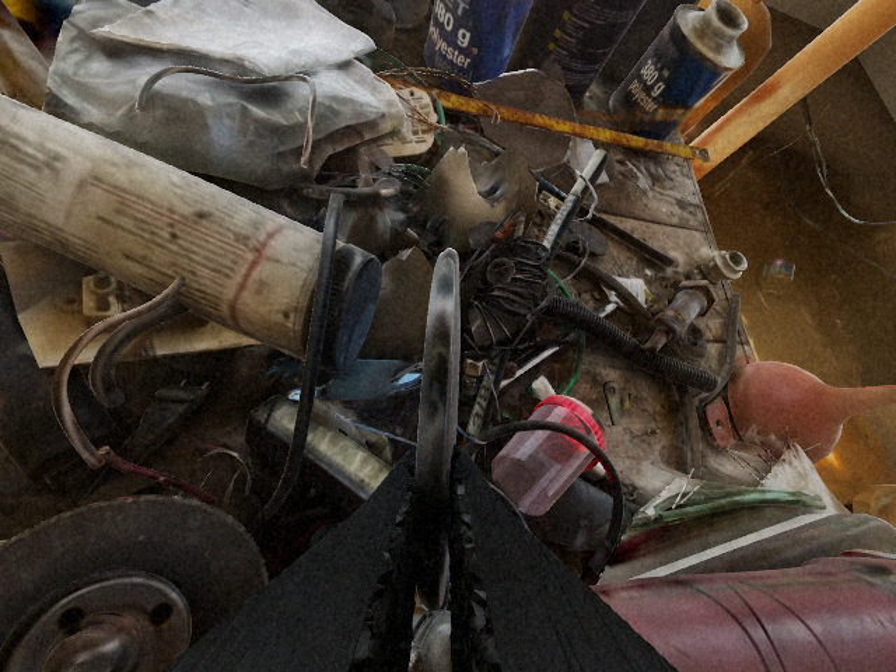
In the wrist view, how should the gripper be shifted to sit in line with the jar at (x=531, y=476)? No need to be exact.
Right: 5 centimetres and down: 7 centimetres.
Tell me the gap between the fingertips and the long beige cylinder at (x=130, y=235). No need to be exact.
14 centimetres.
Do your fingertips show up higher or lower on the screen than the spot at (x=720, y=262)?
Lower.
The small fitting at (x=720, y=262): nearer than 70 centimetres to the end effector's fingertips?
Yes.
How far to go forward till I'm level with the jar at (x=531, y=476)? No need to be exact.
7 centimetres.
